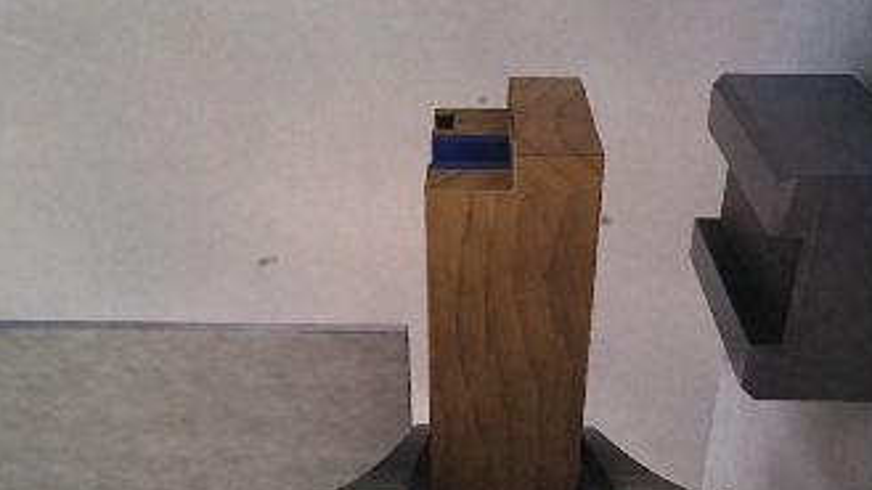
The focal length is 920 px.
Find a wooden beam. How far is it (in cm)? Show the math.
Pixel: (504, 255)
Edges: (427, 316), (591, 316)
Span in pixels = 591 - 427 = 164 px
Actual span ~ 2.6 cm
Depth = focal length * actual span / span in pixels = 920 * 2.6 / 164 = 14.6 cm
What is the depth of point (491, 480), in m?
0.16
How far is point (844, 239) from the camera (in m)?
0.13
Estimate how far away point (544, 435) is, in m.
0.16
